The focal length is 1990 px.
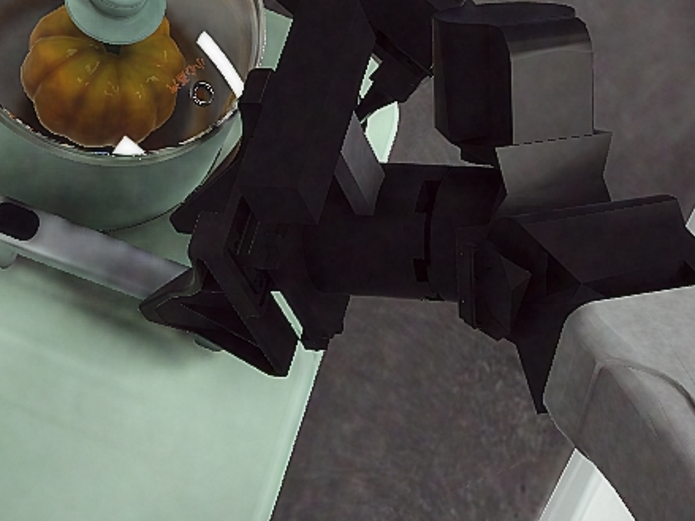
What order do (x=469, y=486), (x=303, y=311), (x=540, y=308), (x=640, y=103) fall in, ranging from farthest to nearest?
(x=640, y=103) → (x=469, y=486) → (x=303, y=311) → (x=540, y=308)

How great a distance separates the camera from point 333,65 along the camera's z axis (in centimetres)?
76.8

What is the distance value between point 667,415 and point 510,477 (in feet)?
1.420

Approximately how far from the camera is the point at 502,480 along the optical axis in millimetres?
1096

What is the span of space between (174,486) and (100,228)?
155mm

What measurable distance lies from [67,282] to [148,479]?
106 millimetres

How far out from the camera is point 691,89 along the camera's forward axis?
4.032 ft

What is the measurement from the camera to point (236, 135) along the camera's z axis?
107.1cm

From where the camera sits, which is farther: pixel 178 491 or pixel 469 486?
pixel 469 486

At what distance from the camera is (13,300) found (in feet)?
3.168

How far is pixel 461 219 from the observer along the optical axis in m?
0.798

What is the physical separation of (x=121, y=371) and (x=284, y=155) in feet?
0.821

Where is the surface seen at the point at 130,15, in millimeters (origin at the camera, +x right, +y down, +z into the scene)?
(-104, -118, 954)

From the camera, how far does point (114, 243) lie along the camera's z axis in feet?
3.118

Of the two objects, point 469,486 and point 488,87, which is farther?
point 469,486

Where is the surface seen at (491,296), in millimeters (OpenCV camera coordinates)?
(54, 14, 745)

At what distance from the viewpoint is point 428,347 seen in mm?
1115
